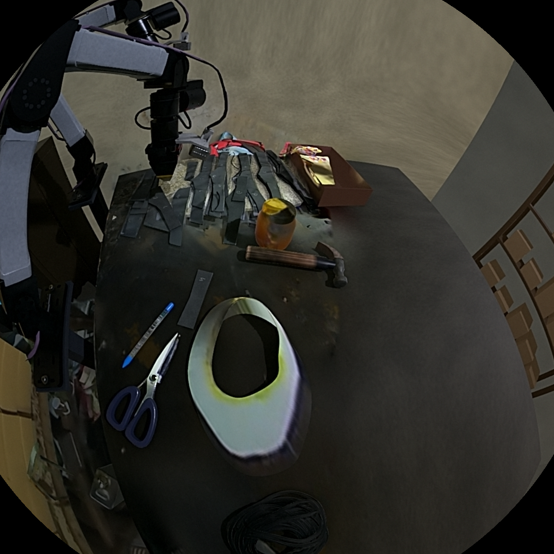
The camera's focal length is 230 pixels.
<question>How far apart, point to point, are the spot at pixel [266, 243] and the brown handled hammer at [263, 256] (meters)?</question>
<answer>Around 0.027 m, point to point.</answer>
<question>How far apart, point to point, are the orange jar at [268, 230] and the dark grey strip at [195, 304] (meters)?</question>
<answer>Around 0.182 m, point to point.</answer>
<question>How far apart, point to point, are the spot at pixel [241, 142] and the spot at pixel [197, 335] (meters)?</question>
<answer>Around 0.889 m, point to point.</answer>
